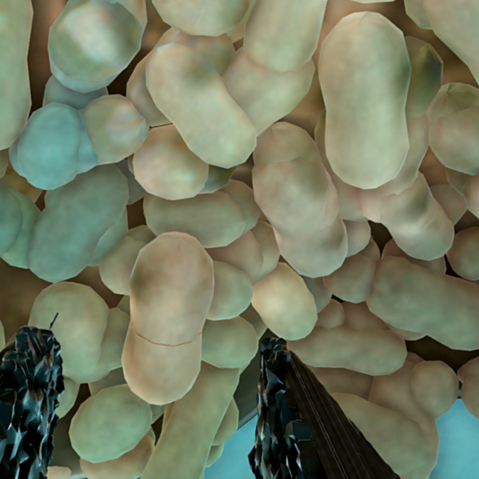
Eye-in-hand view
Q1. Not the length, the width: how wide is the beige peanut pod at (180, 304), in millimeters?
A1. 14 millimeters.

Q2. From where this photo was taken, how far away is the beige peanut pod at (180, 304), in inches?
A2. 5 inches.

